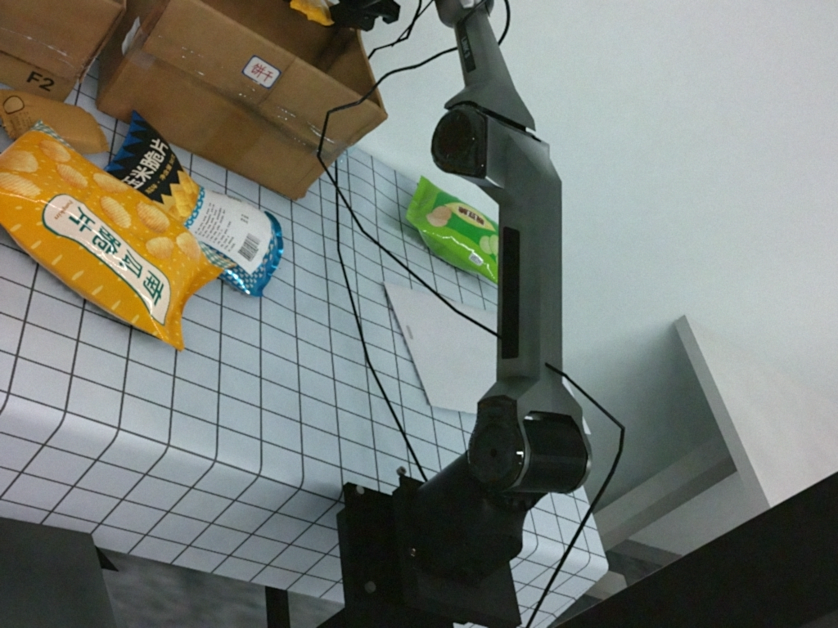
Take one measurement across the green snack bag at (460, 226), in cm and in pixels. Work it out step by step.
Real span ≈ 9.1 cm
Opposite edges: (441, 258), (473, 207)
Apparent span = √((473 - 441)² + (258 - 207)²) = 60 px
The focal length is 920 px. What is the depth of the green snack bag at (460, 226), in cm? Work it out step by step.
Distance from the camera = focal length × real span / apparent span = 920 × 9.1 / 60 = 139.5 cm
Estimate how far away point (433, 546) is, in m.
0.78
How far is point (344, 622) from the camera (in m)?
1.38
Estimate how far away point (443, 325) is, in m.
1.24
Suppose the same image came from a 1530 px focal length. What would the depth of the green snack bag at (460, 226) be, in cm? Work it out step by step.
Distance from the camera = focal length × real span / apparent span = 1530 × 9.1 / 60 = 232.1 cm
